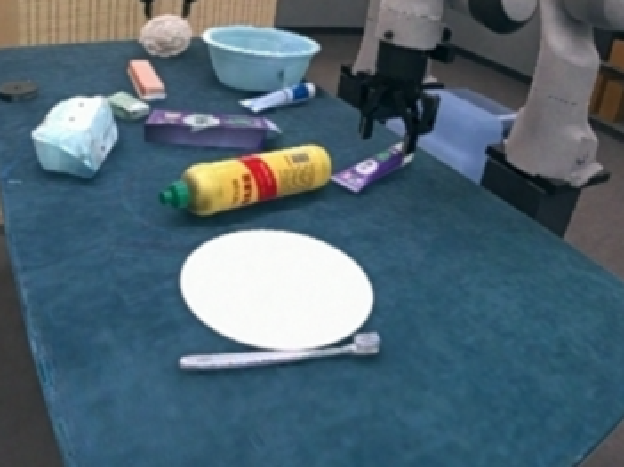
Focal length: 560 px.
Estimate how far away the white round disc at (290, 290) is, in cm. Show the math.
Real size: about 20.1 cm
Edges: (181, 290), (371, 290)
Apparent size = 371 - 181 = 190 px
Depth = focal length * real size / apparent size = 560 * 20.1 / 190 = 59.2 cm
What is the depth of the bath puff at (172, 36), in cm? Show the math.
Real size: about 12.6 cm
Edges: (140, 36), (192, 36)
Apparent size = 192 - 140 = 52 px
Depth = focal length * real size / apparent size = 560 * 12.6 / 52 = 135.7 cm
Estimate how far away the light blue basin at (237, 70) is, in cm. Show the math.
Real size: about 20.7 cm
Edges: (210, 55), (308, 62)
Apparent size = sqrt((308 - 210)^2 + (62 - 55)^2) = 98 px
Depth = focal length * real size / apparent size = 560 * 20.7 / 98 = 118.3 cm
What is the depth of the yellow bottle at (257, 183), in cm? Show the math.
Real size: about 5.7 cm
Edges: (252, 156), (261, 200)
Apparent size = sqrt((261 - 252)^2 + (200 - 156)^2) = 45 px
Depth = focal length * real size / apparent size = 560 * 5.7 / 45 = 70.9 cm
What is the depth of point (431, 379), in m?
0.491
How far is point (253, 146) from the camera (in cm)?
89.4
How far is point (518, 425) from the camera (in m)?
0.445
